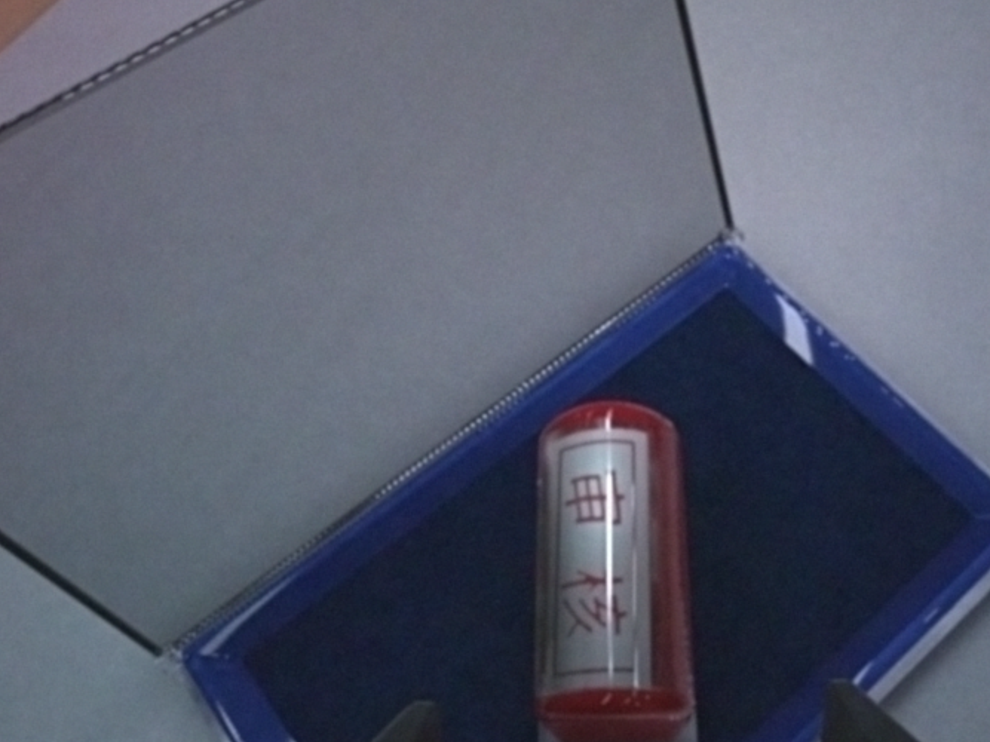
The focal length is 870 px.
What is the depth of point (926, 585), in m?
0.156
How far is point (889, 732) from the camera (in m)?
0.090
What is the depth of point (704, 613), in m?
0.154
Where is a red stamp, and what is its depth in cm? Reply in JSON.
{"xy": [592, 664], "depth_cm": 9.9}
